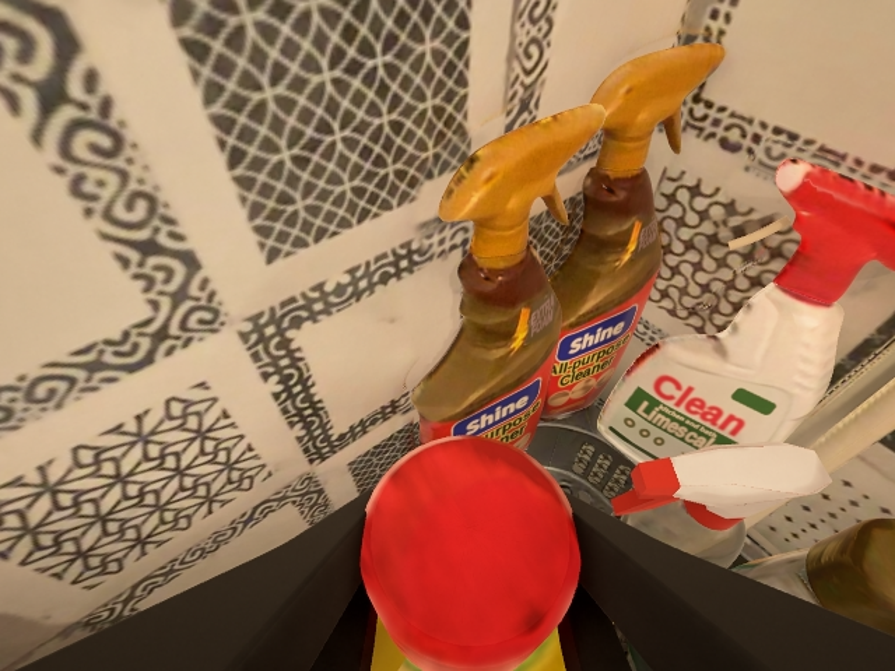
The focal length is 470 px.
Input: How far is the brown spray bottle located at (x=526, y=309) from the end of the gripper fingers? I need it in inches. No need to be exact.
Output: 6 inches.
Input: Quick one: fingertip distance to the white spray bottle located at (x=758, y=382)? I need it in inches. No need to be exact.
Output: 10 inches.
